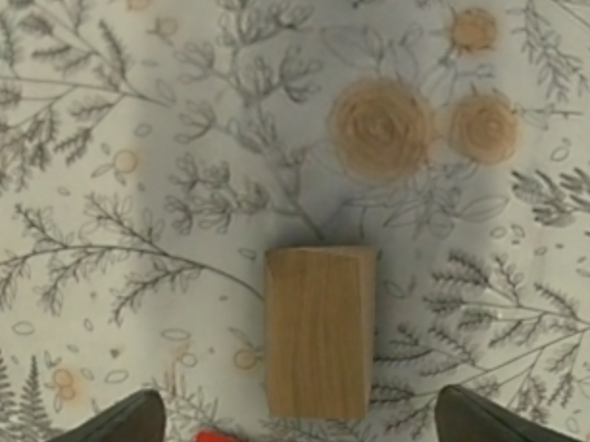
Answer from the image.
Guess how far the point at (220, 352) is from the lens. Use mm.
211 mm.
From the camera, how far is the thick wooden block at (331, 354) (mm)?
186 mm.
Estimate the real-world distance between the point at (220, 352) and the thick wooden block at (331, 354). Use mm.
49 mm.
